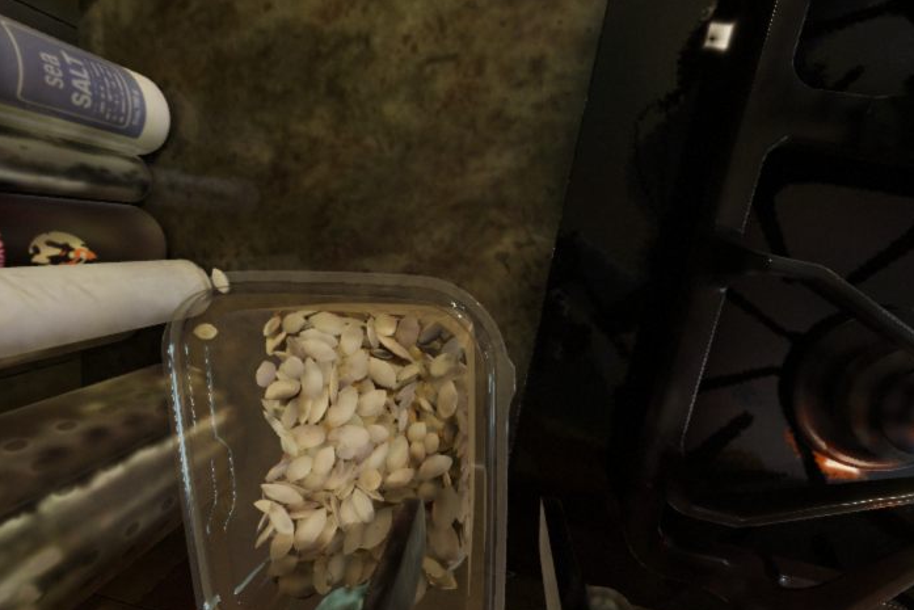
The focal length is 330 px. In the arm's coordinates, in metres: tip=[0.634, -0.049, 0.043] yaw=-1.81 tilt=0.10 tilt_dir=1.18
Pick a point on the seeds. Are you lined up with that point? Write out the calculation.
Seeds: at (447, 467)
Where the gripper would land: (488, 489)
Gap right in the image ≈ -0.024 m
Gap up in the image ≈ -0.015 m (measured in the arm's xy plane; from this camera angle, the point appears above the landing spot)
Image right, in the arm's axes = (cos(yaw), sin(yaw)) = (cos(-1.81), sin(-1.81)) = (-0.237, -0.972)
Image up, in the arm's axes = (-sin(yaw), cos(yaw)) = (0.972, -0.237)
Move = gap right × image right + gap up × image up = -0.024 × (-0.237, -0.972) + (-0.015) × (0.972, -0.237) = (-0.009, 0.027) m
New position = tip + move = (0.634, -0.049) + (-0.009, 0.027) = (0.625, -0.022) m
Distance to move = √((-0.009)² + 0.027²) = 0.028 m
Lined up (within 0.02 m)? 0.028 ≥ 0.02, so no
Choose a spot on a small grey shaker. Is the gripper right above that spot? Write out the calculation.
Small grey shaker: at (81, 162)
Where the gripper would land: (488, 489)
Gap right in the image ≈ -0.215 m
Gap up in the image ≈ 0.136 m
Image right, in the arm's axes = (cos(yaw), sin(yaw)) = (cos(-1.81), sin(-1.81)) = (-0.237, -0.972)
Image up, in the arm's axes = (-sin(yaw), cos(yaw)) = (0.972, -0.237)
Move = gap right × image right + gap up × image up = -0.215 × (-0.237, -0.972) + 0.136 × (0.972, -0.237) = (0.183, 0.177) m
New position = tip + move = (0.634, -0.049) + (0.183, 0.177) = (0.817, 0.128) m
Distance to move = √(0.183² + 0.177²) = 0.255 m
Lined up (within 0.02 m)? 0.255 ≥ 0.02, so no
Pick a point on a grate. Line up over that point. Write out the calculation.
Grate: at (799, 596)
Where the gripper would land: (488, 489)
Gap right in the image ≈ 0.133 m
Gap up in the image ≈ -0.058 m
Image right, in the arm's axes = (cos(yaw), sin(yaw)) = (cos(-1.81), sin(-1.81)) = (-0.237, -0.972)
Image up, in the arm's axes = (-sin(yaw), cos(yaw)) = (0.972, -0.237)
Move = gap right × image right + gap up × image up = 0.133 × (-0.237, -0.972) + (-0.058) × (0.972, -0.237) = (-0.088, -0.116) m
New position = tip + move = (0.634, -0.049) + (-0.088, -0.116) = (0.546, -0.165) m
Distance to move = √((-0.088)² + (-0.116)²) = 0.146 m
Lined up to begin with (within 0.02 m)? 0.146 ≥ 0.02, so no
